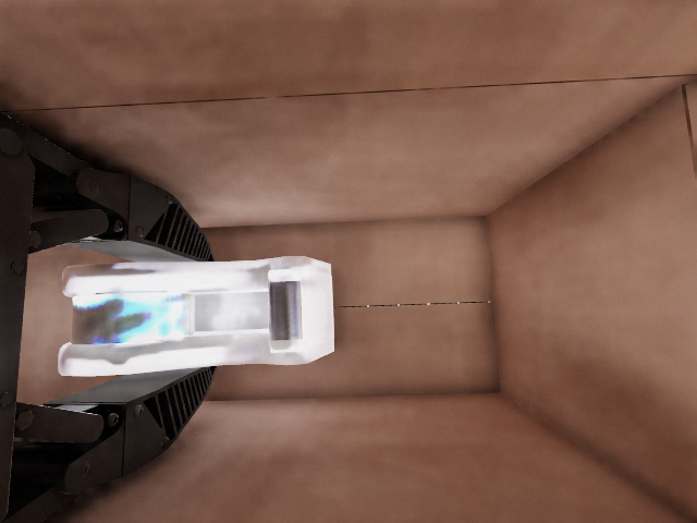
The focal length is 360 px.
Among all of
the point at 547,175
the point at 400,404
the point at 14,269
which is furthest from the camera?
the point at 400,404

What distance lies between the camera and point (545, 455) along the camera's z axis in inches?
4.68

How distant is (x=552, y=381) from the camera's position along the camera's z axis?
14.3 cm

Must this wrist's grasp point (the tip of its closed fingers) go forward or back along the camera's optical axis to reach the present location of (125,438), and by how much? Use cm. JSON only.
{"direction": "back", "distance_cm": 6.8}

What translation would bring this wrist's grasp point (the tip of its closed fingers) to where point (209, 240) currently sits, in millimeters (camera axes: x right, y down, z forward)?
(-6, -39, 34)

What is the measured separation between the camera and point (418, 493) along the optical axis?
9.9 cm

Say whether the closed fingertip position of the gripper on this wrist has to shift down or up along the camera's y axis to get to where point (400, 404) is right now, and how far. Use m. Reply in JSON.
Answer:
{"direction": "down", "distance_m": 0.048}

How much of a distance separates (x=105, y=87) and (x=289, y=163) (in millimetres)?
55

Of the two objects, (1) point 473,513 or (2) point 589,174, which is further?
(2) point 589,174

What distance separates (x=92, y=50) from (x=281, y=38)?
3.6 cm

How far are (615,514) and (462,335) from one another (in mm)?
117

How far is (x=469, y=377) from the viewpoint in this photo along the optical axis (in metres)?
0.199

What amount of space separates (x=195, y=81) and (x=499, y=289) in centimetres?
17.3

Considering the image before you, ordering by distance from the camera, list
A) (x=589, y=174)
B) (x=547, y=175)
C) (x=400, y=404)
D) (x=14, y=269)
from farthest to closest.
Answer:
(x=400, y=404) > (x=547, y=175) > (x=589, y=174) > (x=14, y=269)

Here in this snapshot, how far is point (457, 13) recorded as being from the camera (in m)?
0.061

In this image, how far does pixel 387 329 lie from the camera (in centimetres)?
20.3

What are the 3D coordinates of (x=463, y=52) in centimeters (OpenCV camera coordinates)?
(2.3, -4.1, 7.0)

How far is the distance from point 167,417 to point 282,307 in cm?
6.0

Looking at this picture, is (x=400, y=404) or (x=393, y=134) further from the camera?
(x=400, y=404)

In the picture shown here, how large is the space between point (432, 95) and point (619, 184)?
0.210 feet

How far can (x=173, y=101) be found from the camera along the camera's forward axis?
8.2cm

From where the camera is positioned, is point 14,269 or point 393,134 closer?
point 14,269

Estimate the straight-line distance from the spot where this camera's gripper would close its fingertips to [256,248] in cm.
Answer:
5.2

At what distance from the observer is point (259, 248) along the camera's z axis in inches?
8.31

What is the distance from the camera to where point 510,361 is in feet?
0.601

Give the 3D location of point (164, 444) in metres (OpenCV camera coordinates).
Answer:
(-0.066, 0.065, 0.127)

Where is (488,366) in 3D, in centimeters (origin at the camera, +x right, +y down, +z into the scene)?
(7.9, 5.9, 19.9)
